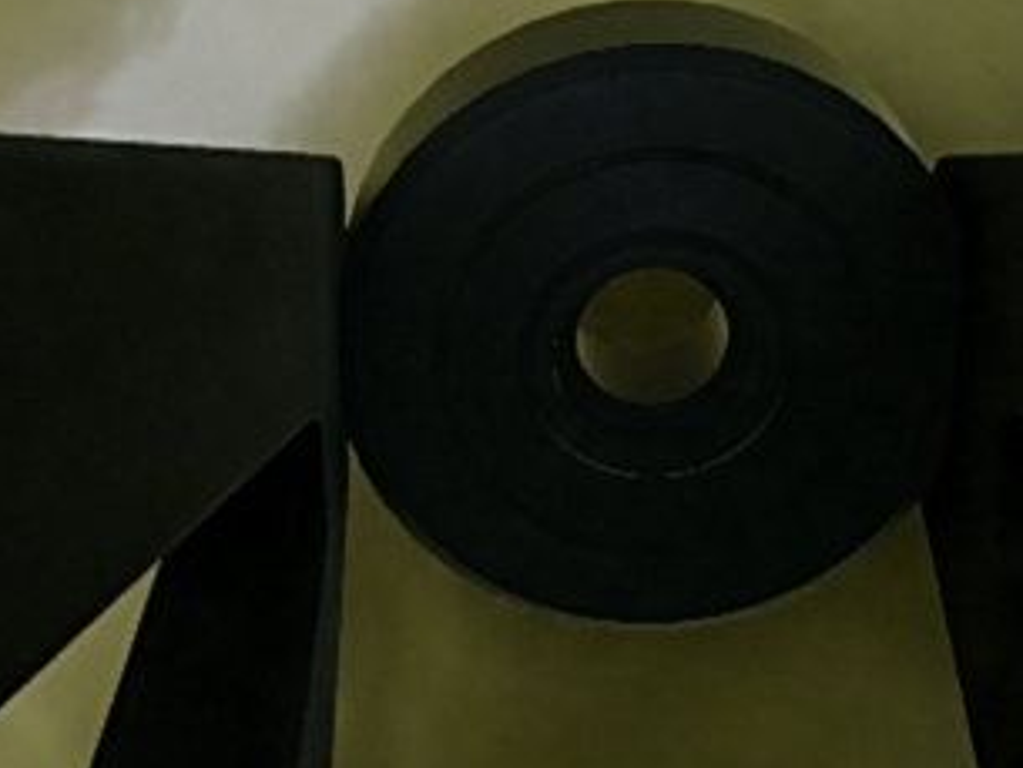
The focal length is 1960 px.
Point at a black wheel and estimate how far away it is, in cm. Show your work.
Location: (454, 451)
Endpoints: (650, 0), (650, 629)
Size in the image = 629 - 0 = 629 px
Actual size ~ 2.8 cm
Depth = focal length * actual size / size in the image = 1960 * 2.8 / 629 = 8.7 cm
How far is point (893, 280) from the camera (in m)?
0.081
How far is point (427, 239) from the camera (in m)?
0.080
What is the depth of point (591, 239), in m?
0.081
